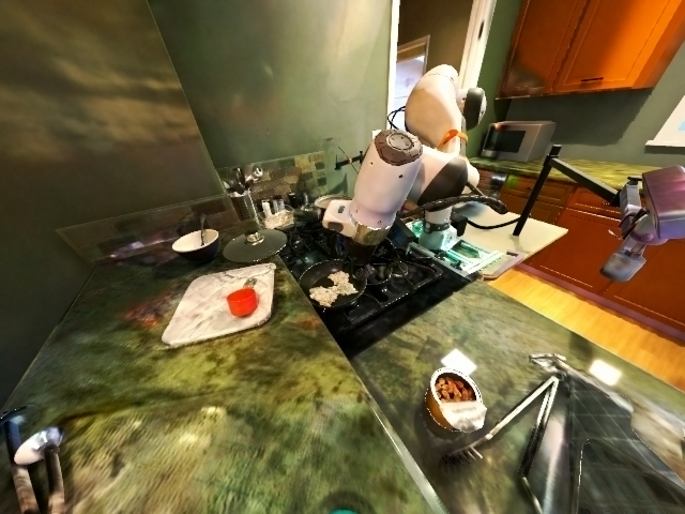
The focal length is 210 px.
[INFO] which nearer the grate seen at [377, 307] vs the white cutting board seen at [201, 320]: the white cutting board
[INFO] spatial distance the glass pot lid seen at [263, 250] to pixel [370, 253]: 0.326 m
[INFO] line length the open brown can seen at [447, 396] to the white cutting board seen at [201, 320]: 0.498 m
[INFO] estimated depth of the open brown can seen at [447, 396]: 0.389 m
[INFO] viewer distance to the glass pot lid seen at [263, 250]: 0.596 m
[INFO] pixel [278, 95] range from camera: 1.088 m
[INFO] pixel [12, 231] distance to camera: 0.523 m
